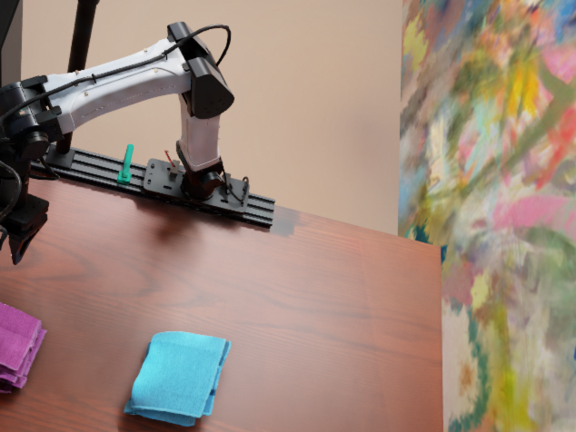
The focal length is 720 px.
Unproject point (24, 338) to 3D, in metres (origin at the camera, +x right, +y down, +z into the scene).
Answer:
(-0.416, 0.193, 1.158)

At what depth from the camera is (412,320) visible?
1456mm

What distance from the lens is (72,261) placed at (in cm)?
128.4

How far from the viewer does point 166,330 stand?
1.283 metres

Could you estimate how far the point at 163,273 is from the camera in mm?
1329

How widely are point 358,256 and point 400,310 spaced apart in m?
0.138

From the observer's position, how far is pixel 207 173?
4.140 ft

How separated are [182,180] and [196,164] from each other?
0.536ft

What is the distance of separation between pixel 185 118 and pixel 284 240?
16.38 inches

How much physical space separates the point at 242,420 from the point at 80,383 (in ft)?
0.913

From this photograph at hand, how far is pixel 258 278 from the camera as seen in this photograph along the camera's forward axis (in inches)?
54.64

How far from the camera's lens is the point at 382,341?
1.413 meters

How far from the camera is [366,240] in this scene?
150.8cm

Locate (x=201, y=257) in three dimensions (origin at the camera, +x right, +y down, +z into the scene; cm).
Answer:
(-16.3, 7.8, 136.9)

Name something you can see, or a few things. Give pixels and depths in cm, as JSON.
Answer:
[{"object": "blue cloth", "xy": [178, 366], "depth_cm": 119.9}]

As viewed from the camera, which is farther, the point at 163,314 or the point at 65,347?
the point at 163,314

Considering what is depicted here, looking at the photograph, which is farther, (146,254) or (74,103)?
(146,254)

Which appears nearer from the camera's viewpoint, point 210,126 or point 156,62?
point 156,62
